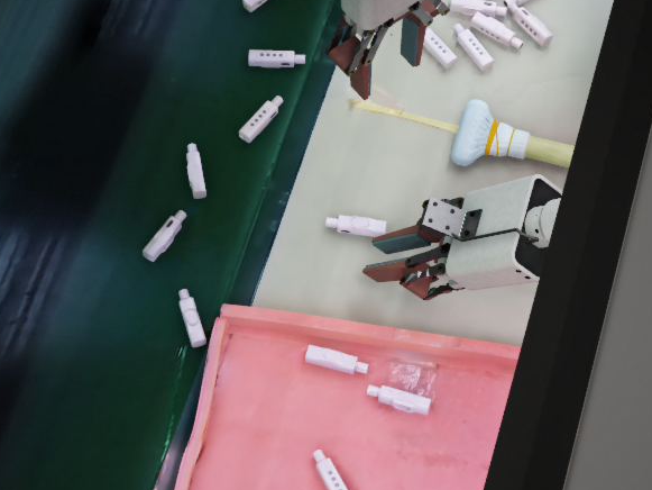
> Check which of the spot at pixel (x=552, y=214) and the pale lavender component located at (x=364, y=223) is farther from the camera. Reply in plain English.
Comparing the spot at pixel (x=552, y=214) with the pale lavender component located at (x=364, y=223), the object at greater depth is the pale lavender component located at (x=364, y=223).
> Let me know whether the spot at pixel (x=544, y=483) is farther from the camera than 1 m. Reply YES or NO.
NO
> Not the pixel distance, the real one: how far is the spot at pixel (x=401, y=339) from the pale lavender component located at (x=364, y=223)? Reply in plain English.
The distance of the spot at pixel (x=401, y=339) from the pale lavender component located at (x=364, y=223) is about 0.13 m.
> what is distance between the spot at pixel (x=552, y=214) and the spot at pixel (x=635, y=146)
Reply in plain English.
The real-world distance between the spot at pixel (x=552, y=214) and the spot at pixel (x=635, y=146) is approximately 0.64 m.
